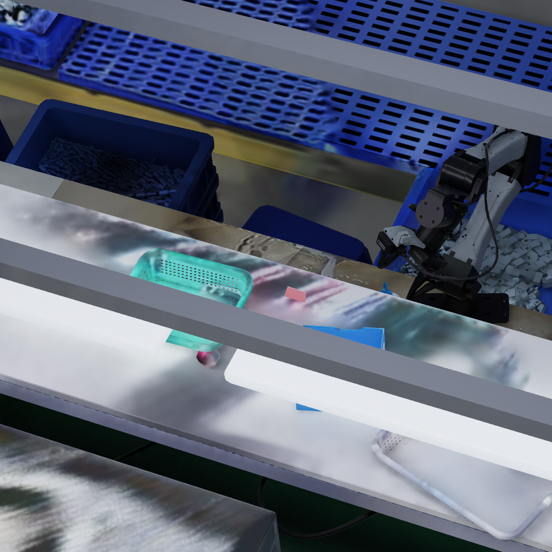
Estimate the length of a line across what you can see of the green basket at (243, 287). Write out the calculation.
Physical span ≈ 21.3 cm
Edge pixels: (139, 258), (251, 291)
Apparent span = √((251 - 139)² + (291 - 258)²) = 117 px
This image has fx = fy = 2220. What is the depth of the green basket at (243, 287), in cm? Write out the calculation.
Distance = focal length × physical span / apparent span = 2220 × 21.3 / 117 = 404.2 cm
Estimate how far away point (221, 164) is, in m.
5.78
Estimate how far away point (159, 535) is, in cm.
367.6
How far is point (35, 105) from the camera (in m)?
5.96
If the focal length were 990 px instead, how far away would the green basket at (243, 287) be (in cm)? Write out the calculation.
Distance = focal length × physical span / apparent span = 990 × 21.3 / 117 = 180.2 cm
